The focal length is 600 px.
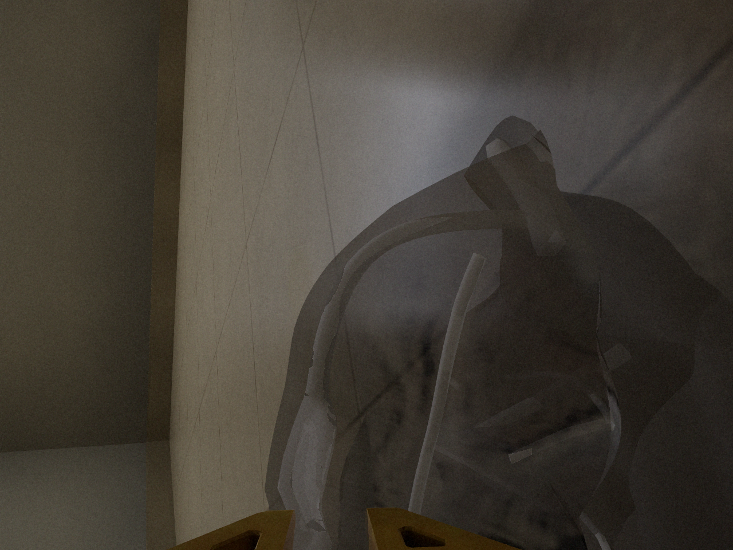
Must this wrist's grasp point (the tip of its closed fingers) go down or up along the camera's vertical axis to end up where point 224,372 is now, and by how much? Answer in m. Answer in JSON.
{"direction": "down", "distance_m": 0.097}

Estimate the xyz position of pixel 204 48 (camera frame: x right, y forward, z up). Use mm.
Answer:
(-345, 1274, 481)

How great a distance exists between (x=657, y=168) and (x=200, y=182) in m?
1.214

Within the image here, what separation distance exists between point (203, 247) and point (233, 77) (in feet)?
1.398

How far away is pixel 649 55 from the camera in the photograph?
0.142 m

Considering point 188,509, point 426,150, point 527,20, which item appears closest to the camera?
point 527,20

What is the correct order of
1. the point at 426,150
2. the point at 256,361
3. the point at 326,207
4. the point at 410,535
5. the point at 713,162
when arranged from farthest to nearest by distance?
the point at 256,361 > the point at 326,207 > the point at 426,150 > the point at 713,162 > the point at 410,535

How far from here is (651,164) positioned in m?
0.141

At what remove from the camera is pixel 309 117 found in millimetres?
437

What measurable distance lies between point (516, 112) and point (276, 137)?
38.4cm

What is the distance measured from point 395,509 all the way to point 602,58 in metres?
0.128

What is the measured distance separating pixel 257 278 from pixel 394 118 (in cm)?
35.8

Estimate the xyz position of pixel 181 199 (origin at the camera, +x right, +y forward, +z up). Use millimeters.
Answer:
(-591, 1911, 242)

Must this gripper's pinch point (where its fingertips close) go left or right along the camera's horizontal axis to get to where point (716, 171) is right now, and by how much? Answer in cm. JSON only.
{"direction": "right", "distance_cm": 7.9}

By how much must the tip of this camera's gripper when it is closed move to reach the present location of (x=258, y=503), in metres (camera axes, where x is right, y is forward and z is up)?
(-0.099, 0.488, -0.182)

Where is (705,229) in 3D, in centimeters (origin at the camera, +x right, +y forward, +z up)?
(7.2, 12.7, 1.0)

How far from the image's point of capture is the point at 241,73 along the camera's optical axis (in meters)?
0.755

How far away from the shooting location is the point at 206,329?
1.077 m

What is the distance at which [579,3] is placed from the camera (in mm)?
166

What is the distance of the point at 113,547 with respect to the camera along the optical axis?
1.668 metres

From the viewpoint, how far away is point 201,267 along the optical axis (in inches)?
47.36

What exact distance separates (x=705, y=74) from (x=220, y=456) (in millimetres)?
835

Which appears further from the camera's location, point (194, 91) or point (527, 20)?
point (194, 91)

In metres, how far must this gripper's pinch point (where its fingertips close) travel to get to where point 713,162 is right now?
0.107

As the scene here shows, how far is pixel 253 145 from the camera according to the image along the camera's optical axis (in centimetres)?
65.7

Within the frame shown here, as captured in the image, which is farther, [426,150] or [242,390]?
[242,390]

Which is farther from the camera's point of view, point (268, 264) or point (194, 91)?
point (194, 91)
